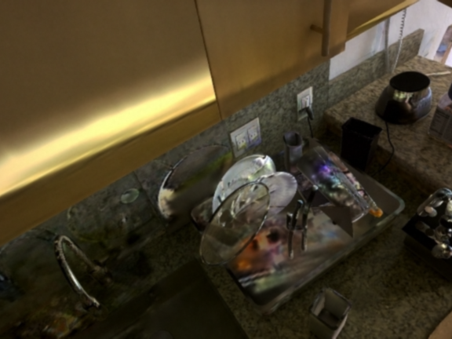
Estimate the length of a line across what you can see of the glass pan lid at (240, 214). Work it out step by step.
Real span ≈ 23.0 cm
Endpoints: (207, 265), (262, 182)
Apparent span = √((262 − 207)² + (265 − 182)²) = 100 px
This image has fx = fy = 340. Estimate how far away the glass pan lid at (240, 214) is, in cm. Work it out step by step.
Distance = focal length × real span / apparent span = 340 × 23.0 / 100 = 78.2 cm
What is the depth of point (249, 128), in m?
1.07
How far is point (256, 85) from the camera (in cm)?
57.8
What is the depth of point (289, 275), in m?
0.97
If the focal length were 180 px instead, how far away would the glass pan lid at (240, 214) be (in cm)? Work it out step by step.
Distance = focal length × real span / apparent span = 180 × 23.0 / 100 = 41.4 cm
